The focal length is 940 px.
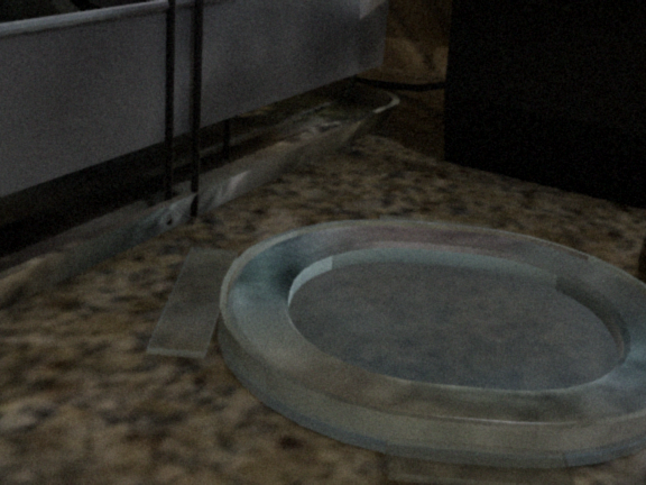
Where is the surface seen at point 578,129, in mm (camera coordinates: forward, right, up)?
(462, 127, 56)

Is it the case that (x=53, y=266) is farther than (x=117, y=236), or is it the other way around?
(x=117, y=236)

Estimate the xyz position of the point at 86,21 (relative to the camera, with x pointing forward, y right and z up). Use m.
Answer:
(0.322, -0.080, 0.075)

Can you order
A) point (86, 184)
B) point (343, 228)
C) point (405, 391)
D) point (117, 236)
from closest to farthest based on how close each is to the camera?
point (405, 391), point (117, 236), point (343, 228), point (86, 184)

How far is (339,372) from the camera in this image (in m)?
0.280

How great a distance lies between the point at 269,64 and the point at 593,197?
18.1 cm

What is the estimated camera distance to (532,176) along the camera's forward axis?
0.493m

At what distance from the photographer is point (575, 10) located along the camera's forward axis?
0.438 metres

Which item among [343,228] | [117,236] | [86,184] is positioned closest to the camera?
[117,236]

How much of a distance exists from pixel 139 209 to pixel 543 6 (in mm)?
212

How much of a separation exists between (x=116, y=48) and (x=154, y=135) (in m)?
0.043

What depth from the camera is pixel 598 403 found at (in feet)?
0.901

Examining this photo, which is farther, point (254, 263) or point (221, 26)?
point (221, 26)

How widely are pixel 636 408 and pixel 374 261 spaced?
132 mm

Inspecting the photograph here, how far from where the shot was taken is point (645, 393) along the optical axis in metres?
0.282

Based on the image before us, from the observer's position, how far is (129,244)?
1.230ft

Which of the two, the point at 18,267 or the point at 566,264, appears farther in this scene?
the point at 566,264

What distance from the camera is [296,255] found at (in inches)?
14.05

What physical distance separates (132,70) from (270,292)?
0.100 metres

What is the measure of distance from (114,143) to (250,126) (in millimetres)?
187

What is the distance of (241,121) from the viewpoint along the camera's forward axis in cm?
54.1

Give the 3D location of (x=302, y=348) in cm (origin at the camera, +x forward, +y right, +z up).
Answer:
(29.2, -0.6, -3.3)

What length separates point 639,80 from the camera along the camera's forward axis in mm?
436
